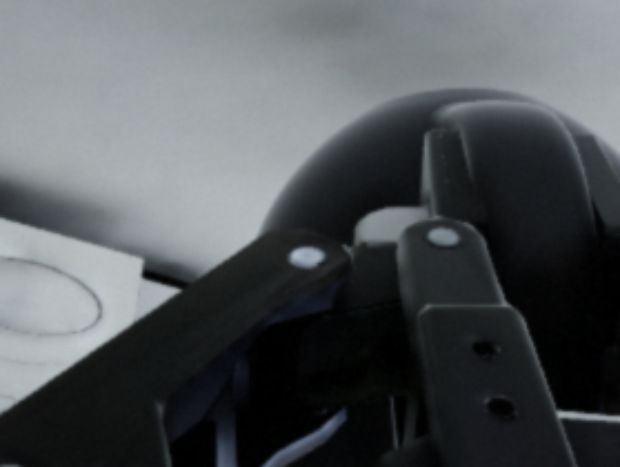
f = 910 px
Estimate the true distance between the surface at (230, 87) and the surface at (154, 454).
(A) 9.6 cm
(B) 20.2 cm
Answer:
B
Please compute the straight-line distance between the surface at (38, 436) and the surface at (507, 414).
(A) 4.3 cm
(B) 9.4 cm
Answer:
A
Between the surface at (596, 47) and the surface at (145, 156), what's the distance?
(A) 16.9 cm
(B) 32.3 cm
(C) 61.8 cm
Answer:
A
Checking: how far is the surface at (405, 292) from my camera right now?
(A) 21.6 cm
(B) 41.4 cm
(C) 79.6 cm
(D) 11.2 cm
Answer:
D
